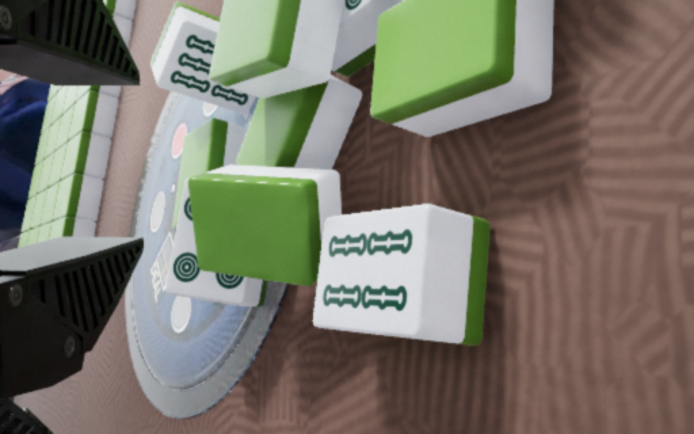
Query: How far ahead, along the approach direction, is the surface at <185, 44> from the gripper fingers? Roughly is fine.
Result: 9 centimeters
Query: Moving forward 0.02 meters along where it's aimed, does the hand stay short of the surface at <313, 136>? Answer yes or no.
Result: Yes
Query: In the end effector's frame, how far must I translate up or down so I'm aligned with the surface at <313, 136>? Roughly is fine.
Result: 1 centimeter up
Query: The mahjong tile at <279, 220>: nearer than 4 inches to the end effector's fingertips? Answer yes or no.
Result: Yes
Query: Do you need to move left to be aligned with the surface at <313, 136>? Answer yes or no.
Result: No
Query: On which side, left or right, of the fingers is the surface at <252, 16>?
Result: Right
